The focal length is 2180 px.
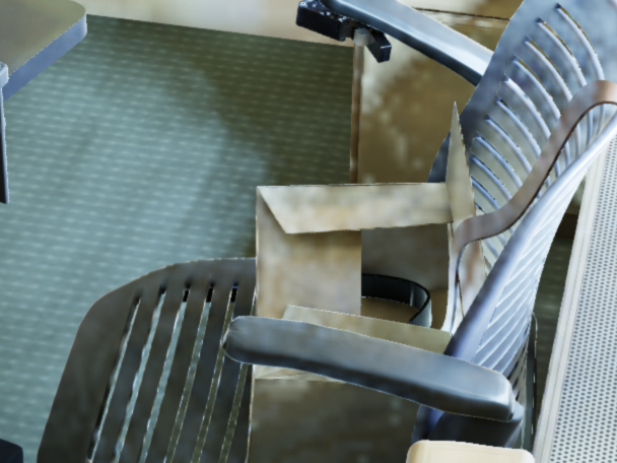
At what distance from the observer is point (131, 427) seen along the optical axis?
2.191 meters

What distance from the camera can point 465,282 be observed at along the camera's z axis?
2140mm

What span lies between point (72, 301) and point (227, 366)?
87.5 centimetres

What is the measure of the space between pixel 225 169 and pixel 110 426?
4.231ft

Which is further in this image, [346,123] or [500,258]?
[346,123]

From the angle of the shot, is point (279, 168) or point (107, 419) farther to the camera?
point (279, 168)

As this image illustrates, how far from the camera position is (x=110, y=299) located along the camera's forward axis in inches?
94.12

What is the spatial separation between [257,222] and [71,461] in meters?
0.311

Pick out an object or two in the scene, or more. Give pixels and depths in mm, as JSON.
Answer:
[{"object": "black office chair", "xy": [491, 357], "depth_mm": 1992}, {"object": "black belt", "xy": [406, 294], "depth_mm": 2350}]

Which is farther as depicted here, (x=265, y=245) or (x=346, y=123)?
(x=346, y=123)

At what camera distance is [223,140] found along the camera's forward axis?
3.515 metres

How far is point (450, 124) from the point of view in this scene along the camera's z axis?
3213 millimetres

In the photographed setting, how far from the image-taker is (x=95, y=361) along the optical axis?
2286 millimetres

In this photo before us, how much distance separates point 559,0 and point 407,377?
49.8cm

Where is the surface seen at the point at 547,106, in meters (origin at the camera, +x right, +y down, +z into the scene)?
(0.237, -0.124, 2.162)

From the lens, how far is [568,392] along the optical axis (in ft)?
6.635

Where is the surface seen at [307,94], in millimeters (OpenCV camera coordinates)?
(-1, -228, 3640)

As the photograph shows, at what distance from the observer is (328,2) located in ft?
7.399
